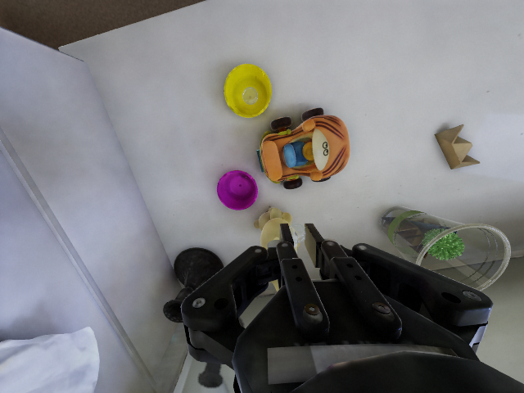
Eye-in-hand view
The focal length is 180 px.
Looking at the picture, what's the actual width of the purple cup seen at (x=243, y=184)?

61 millimeters.

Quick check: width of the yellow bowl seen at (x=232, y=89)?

59 millimeters.

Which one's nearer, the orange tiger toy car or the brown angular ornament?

The orange tiger toy car.

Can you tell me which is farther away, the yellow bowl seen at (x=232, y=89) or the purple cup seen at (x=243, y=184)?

The purple cup.

